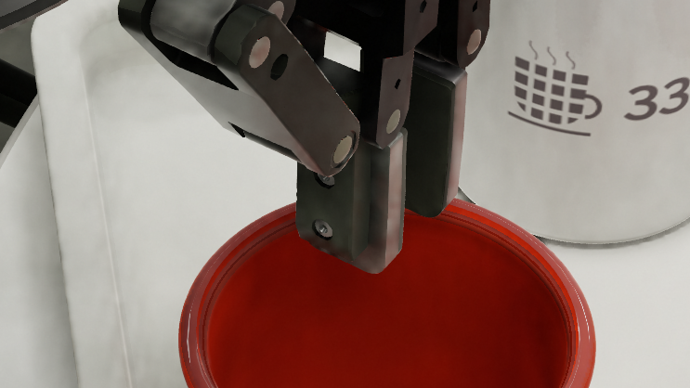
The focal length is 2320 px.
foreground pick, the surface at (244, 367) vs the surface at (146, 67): The surface at (244, 367)
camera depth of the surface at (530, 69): 60.4 cm
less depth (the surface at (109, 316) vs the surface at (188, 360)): The surface at (188, 360)
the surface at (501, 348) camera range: 55.3 cm
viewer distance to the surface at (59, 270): 63.9 cm
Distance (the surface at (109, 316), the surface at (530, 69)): 12.6 cm
